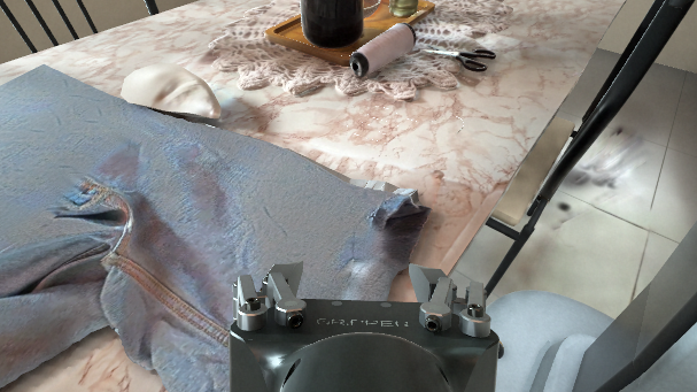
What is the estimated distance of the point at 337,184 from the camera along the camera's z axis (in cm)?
38.5

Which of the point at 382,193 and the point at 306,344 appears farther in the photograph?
the point at 382,193

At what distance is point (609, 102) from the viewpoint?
0.511 m

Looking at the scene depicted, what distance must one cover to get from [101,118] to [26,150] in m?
0.091

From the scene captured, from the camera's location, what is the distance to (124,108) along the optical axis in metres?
0.486

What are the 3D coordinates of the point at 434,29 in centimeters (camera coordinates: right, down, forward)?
(17.4, -33.6, 68.5)

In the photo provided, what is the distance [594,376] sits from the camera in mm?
552

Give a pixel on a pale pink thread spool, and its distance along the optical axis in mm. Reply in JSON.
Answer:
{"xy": [379, 56], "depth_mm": 539}

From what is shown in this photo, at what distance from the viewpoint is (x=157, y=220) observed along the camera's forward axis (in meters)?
0.349

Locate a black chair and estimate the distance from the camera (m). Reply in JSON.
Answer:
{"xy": [651, 40], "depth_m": 0.447}

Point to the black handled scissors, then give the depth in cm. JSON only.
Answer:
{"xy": [459, 59], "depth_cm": 58.5}

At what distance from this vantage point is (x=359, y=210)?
14.12 inches

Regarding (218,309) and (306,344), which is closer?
(306,344)

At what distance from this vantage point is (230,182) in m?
0.387

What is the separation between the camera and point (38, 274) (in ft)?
1.003

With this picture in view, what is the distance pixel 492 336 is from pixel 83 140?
1.702 feet

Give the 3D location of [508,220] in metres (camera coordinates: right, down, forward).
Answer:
(0.375, 0.057, 0.800)

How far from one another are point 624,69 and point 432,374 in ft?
1.934

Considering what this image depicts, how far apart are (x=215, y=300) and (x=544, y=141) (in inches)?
39.01

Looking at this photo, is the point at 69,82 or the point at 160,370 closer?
the point at 160,370
